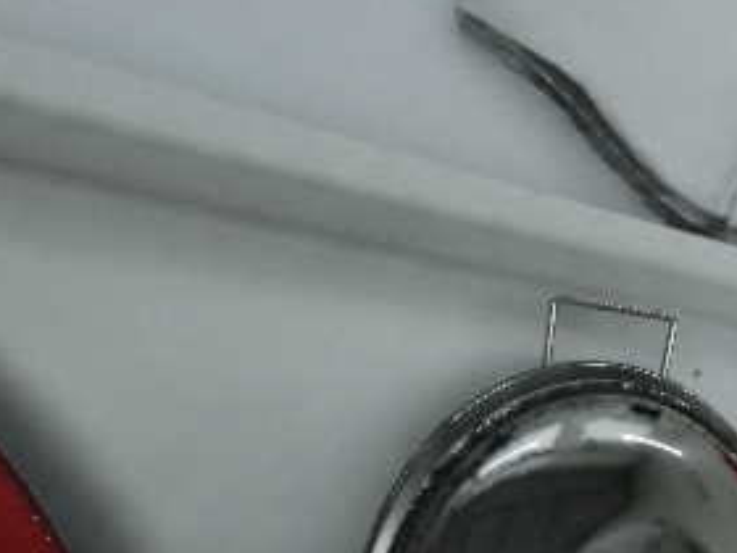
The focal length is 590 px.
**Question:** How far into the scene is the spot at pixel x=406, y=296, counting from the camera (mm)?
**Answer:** 156 mm

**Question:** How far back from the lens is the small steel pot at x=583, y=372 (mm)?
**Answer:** 112 mm

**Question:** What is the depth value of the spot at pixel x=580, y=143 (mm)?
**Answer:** 191 mm

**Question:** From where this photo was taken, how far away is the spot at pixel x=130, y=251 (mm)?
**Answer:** 152 mm

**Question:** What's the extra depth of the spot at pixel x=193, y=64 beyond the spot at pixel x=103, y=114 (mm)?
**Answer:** 40 mm

